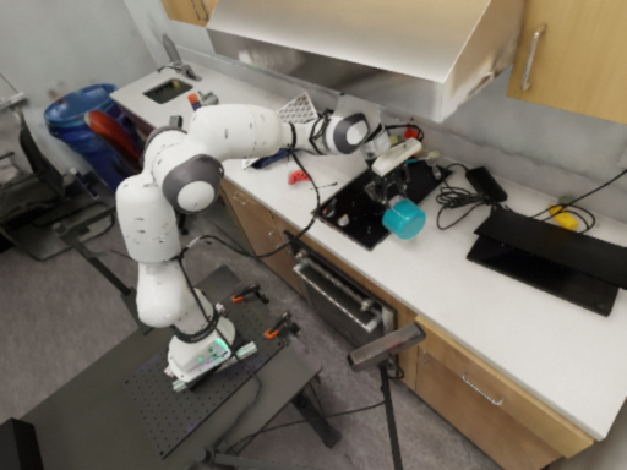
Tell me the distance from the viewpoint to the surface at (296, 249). 1460 mm
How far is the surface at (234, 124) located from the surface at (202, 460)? 727 mm
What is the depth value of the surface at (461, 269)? 1043 mm
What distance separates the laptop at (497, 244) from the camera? 1059 mm
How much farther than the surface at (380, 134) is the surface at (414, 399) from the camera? 736 mm
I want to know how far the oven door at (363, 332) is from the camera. 1487 mm
